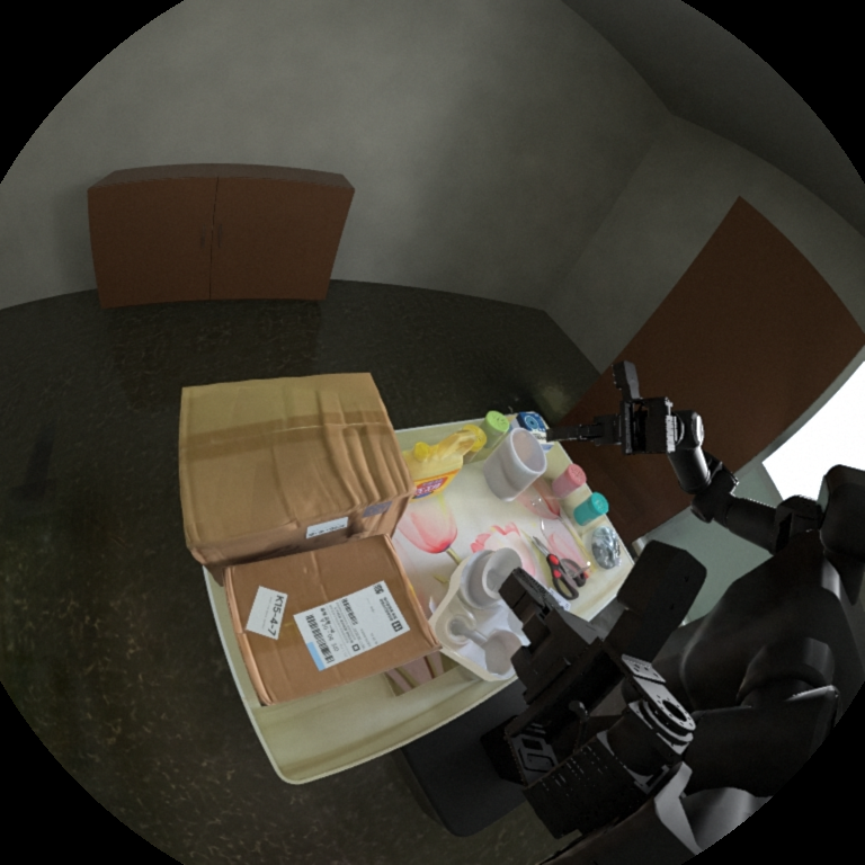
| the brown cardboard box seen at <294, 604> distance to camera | 356 mm |
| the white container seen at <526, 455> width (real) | 159 mm |
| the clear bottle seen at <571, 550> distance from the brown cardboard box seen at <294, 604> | 580 mm |
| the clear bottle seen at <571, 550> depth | 686 mm |
